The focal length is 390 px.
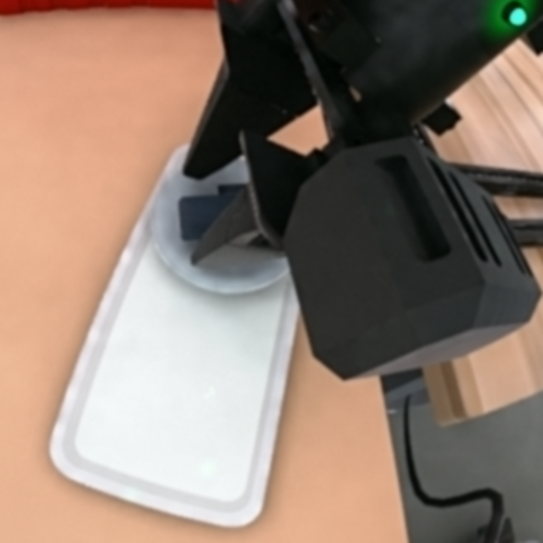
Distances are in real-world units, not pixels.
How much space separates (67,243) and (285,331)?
11.3cm

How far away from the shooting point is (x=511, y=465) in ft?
3.180

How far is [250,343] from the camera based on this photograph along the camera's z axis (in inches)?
6.40

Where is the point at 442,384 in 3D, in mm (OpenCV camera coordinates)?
(112, 79, 238)

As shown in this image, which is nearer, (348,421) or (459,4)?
(459,4)

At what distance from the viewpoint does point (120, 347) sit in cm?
15.0

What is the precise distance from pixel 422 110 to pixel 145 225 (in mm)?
134

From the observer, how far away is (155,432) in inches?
5.43

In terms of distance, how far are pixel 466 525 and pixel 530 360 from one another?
3.257 ft

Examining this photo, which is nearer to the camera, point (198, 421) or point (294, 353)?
point (198, 421)

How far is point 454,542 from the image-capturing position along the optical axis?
2.765ft

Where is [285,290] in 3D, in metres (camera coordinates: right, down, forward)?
(0.006, 0.009, 0.177)

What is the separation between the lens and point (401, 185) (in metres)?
0.062

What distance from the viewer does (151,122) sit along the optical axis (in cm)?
22.3

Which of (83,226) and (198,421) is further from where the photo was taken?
(83,226)

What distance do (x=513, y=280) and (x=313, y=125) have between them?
0.701 feet

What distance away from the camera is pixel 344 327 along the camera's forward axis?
0.188 feet

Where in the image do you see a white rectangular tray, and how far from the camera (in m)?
[201, 391], 0.149 m
